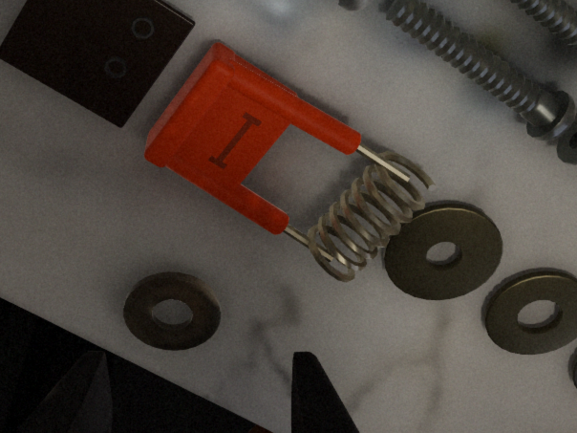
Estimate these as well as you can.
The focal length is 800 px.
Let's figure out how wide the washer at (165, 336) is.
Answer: 1.8 cm
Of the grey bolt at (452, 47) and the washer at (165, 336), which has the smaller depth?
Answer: the grey bolt
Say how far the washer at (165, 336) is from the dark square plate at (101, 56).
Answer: 5.8 cm
